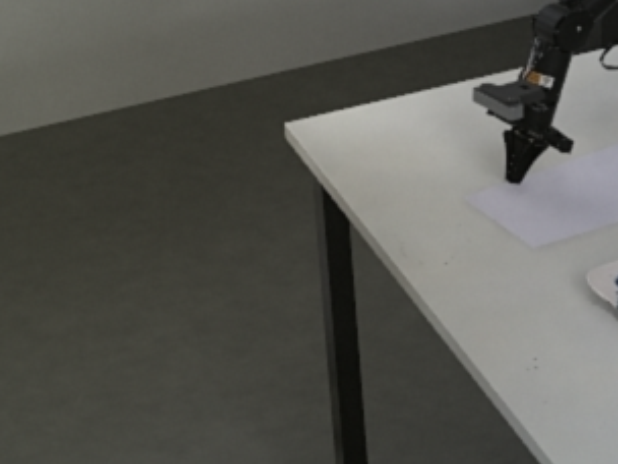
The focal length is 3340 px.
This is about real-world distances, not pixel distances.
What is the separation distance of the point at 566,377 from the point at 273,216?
7.106 ft

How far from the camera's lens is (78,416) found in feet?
19.05

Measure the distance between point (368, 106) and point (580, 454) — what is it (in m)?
1.08

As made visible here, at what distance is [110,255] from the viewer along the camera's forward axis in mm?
6335

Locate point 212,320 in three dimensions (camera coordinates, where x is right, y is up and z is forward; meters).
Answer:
(-0.176, -0.161, 6.078)

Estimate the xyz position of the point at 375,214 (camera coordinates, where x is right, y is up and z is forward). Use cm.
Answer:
(9.4, 2.5, 475.8)

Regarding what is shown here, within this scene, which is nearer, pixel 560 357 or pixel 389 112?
pixel 560 357

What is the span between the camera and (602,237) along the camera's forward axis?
4646 millimetres

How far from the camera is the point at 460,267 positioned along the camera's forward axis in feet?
15.08

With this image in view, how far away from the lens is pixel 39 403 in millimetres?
5854

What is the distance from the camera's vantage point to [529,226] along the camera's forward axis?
4.68 meters

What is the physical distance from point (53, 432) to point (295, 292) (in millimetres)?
616

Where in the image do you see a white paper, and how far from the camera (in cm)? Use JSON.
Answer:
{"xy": [582, 206], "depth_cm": 472.8}

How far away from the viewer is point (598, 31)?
670.1 cm

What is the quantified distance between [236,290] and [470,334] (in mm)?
1781

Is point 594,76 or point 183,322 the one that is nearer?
point 594,76

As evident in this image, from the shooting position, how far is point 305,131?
5018 millimetres

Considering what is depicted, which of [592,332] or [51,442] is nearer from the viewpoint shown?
[592,332]
